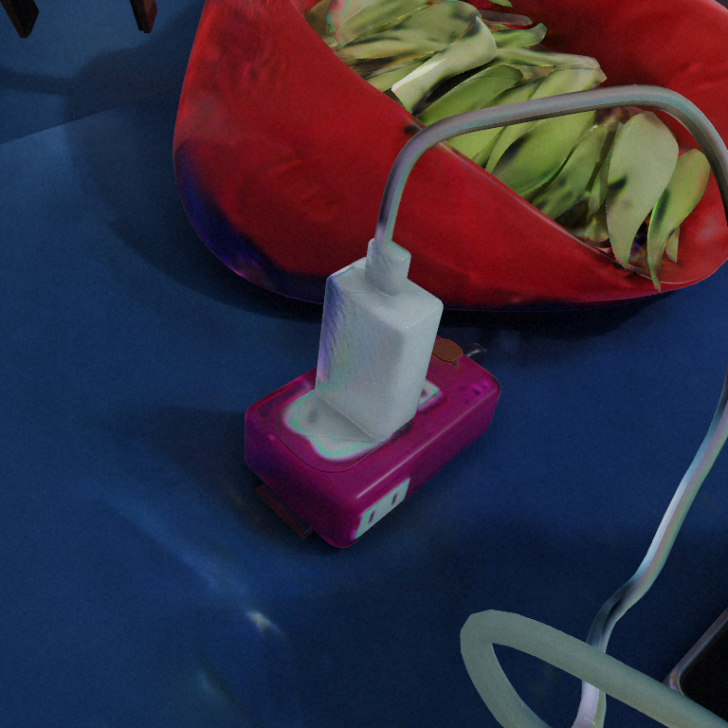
camera to the charging cable at 553,650 distance pls
No need to be exact.
Answer: 5 inches
So how much further back is the palm leaf at 635,165 than the white plug adapter at 399,335, then? No need to be exact.
Answer: 7 inches
How far away does point 550,23 sit from the point where this was shot? No need to be exact.
Answer: 22 inches
Determine the distance from the white plug adapter at 399,335 to point 550,23. No need to be exact.
Answer: 18 inches
which is nearer, point 417,274 or the magenta power strip at 357,478
Answer: the magenta power strip at 357,478
